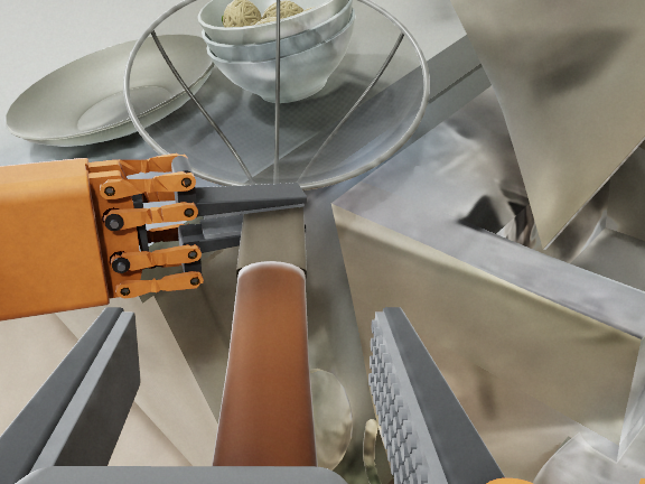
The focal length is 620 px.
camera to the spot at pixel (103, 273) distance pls About 346 millimetres.
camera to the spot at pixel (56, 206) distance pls About 317 millimetres.
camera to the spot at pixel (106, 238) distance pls About 345 millimetres.
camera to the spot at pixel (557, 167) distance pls About 407 millimetres.
